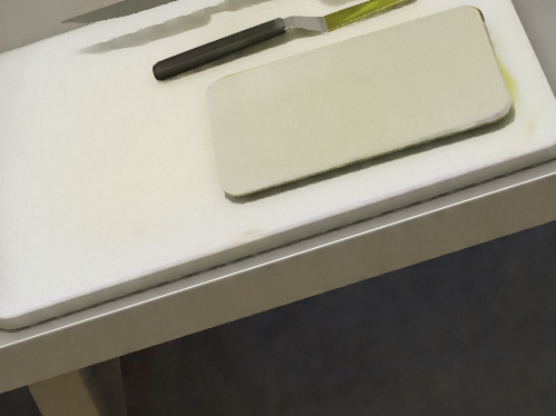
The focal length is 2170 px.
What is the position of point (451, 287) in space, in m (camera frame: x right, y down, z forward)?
(0.150, 0.069, 1.881)

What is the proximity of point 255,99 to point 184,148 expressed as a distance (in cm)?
6.1

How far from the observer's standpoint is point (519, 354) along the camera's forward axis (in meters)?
1.800

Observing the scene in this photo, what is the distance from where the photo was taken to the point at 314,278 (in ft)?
4.738

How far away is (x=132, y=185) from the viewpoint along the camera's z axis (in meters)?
1.508

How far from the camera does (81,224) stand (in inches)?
58.68

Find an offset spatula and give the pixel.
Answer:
(181, 65)

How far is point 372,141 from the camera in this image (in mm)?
1456

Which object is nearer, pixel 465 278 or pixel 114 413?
pixel 465 278

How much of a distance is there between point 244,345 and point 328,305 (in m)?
0.082

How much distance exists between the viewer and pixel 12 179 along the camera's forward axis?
61.01 inches

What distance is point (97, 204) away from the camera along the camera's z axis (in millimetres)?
1502

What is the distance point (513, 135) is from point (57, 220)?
0.319m

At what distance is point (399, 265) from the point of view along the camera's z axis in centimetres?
144.8

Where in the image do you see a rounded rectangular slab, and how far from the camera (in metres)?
[396,63], 1.508 metres

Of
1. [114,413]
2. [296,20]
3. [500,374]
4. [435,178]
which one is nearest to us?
[435,178]

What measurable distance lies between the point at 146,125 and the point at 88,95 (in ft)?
0.229

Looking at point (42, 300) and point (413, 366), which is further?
point (413, 366)

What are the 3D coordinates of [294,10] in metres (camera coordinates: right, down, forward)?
(0.012, -0.147, 1.613)
